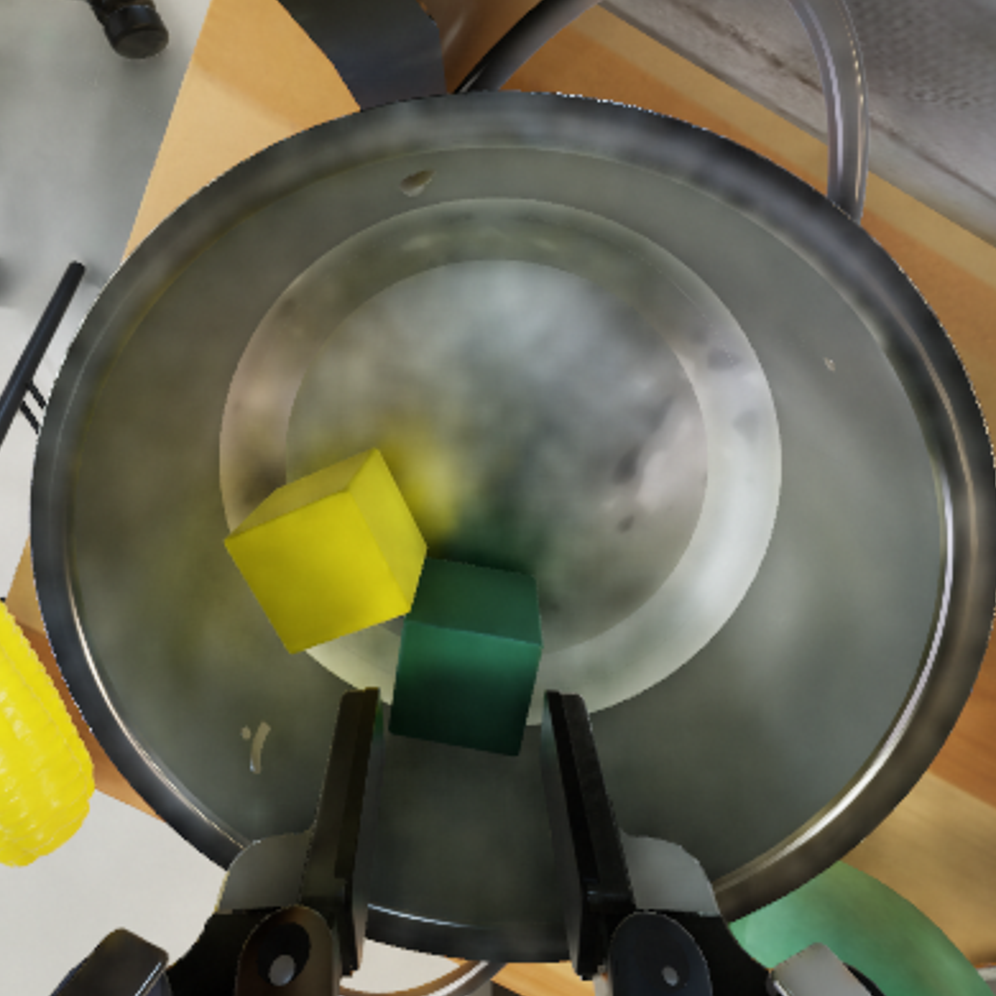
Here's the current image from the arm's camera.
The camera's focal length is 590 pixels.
Query: How wide is the green block located at 460,675, so I know how far to open the claw? Round it. Reply in plain English.
Result: Something like 3 cm.
Query: Is the width of the yellow block located at 307,547 above 2 cm? Reply YES or NO.
Result: YES
Query: dist the yellow block located at 307,547 to the green block located at 460,675? Round it. Reply in plain English.
Result: I'd say 4 cm.
Query: How much distance separates the camera from the yellow block located at 307,547? Round it. Reply in plain English.
Result: 12 cm from the camera.
Query: i need the depth for the green block located at 460,675
Round it. Reply in plain English.
Result: Close to 12 cm.
